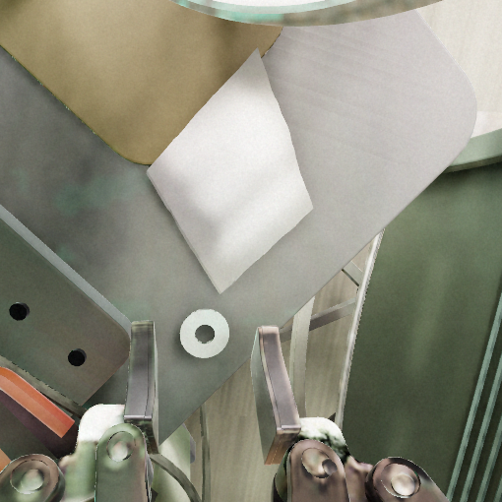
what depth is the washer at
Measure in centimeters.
about 14.3 centimetres
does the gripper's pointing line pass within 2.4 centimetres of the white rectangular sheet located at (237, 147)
no
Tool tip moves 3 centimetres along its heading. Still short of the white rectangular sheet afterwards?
yes
